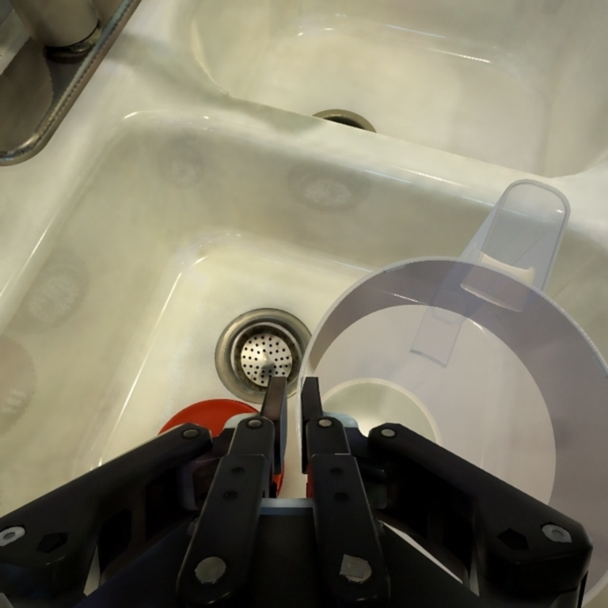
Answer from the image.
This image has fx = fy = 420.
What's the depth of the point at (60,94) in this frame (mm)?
It's about 327 mm away.
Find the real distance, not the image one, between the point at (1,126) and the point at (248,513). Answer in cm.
Around 35.3 cm.
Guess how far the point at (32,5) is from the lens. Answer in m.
Close to 0.301 m.
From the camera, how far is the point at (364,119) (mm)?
601 mm from the camera.
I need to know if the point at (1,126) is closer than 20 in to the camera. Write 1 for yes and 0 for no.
1
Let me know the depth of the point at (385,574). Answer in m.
Its depth is about 0.075 m.
